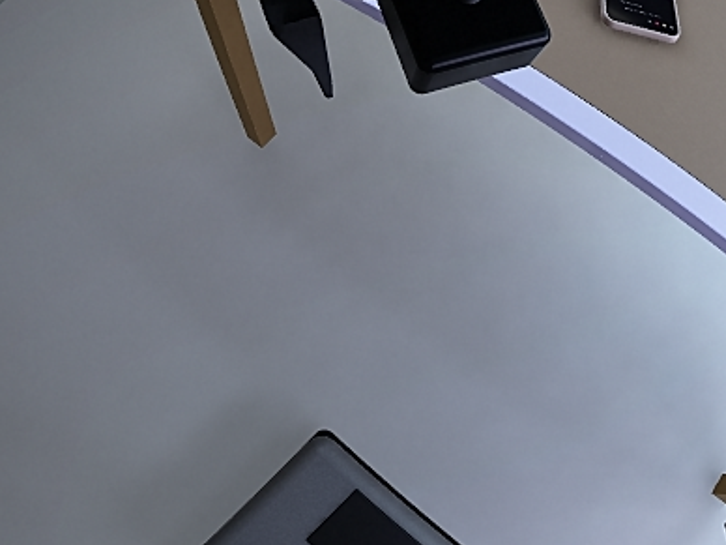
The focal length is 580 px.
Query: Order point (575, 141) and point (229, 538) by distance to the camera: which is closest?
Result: point (575, 141)
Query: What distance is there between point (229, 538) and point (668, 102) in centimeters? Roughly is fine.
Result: 109
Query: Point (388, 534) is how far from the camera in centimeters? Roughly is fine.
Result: 107
